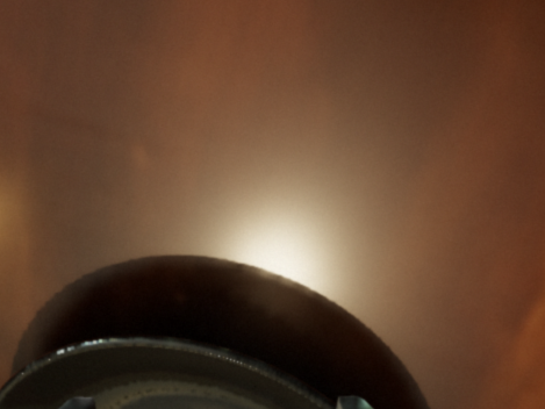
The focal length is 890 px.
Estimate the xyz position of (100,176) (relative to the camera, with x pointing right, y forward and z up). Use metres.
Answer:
(-0.052, 0.266, 0.009)

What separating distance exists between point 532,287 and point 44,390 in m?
0.158

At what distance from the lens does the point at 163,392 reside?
0.960 feet

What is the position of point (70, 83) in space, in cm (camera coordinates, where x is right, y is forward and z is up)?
(-5.8, 25.4, 3.5)

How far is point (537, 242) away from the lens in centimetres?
24.5

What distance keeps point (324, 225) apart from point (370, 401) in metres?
0.065

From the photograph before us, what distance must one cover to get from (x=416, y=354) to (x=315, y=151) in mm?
73

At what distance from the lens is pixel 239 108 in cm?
24.6

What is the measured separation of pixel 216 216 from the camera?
26.4cm

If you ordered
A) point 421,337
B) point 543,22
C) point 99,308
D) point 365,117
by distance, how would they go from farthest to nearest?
point 99,308 > point 421,337 > point 365,117 > point 543,22

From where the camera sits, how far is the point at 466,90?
0.229 metres

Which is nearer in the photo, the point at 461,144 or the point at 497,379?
the point at 461,144

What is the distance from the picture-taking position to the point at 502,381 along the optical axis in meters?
0.269

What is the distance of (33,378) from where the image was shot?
0.922ft

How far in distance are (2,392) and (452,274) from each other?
0.147 metres

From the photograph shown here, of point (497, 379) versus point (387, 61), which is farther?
point (497, 379)

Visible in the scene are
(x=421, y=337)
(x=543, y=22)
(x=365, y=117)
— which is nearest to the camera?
(x=543, y=22)

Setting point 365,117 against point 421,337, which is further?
point 421,337

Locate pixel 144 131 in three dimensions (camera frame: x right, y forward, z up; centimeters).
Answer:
(-3.7, 25.6, 2.1)

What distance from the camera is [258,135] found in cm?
24.8

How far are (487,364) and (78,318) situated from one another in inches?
5.22

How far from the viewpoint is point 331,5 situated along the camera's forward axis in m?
0.227
